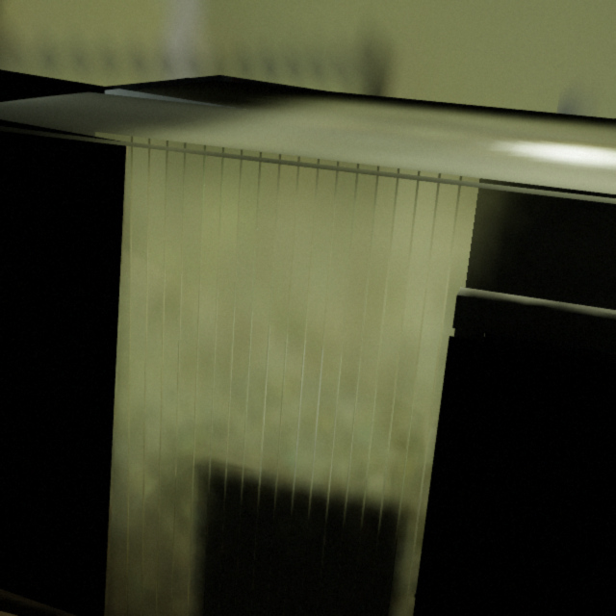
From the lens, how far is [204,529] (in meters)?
4.453

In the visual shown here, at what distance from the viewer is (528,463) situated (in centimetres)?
354.9

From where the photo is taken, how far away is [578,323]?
3.529 metres

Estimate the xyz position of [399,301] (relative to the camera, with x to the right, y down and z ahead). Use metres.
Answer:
(0.384, -0.026, 3.834)

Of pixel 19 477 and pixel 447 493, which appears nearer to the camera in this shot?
pixel 447 493

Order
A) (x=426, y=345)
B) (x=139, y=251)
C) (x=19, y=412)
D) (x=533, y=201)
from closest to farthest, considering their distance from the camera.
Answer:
(x=533, y=201)
(x=426, y=345)
(x=139, y=251)
(x=19, y=412)

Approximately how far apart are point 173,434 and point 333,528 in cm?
86.9

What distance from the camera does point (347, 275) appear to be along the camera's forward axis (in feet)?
12.672

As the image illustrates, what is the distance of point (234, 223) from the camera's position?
12.937ft

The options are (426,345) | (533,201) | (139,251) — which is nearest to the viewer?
(533,201)

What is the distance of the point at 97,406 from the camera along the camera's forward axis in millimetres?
4403

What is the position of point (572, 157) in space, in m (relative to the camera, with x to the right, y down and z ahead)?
(1.283, -0.731, 4.457)

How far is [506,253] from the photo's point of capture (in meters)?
3.650

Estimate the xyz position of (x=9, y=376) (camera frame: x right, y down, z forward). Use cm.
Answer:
(-147.7, 34.0, 453.9)

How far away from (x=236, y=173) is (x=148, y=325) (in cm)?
84.6

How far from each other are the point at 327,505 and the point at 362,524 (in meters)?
0.178

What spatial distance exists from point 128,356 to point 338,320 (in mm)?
1044

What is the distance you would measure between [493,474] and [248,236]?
1.416 m

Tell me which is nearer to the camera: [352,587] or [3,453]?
[352,587]

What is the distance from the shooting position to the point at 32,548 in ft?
15.750

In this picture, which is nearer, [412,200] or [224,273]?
[412,200]

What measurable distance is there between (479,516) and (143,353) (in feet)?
5.520

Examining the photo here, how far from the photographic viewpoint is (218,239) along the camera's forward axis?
13.077 ft
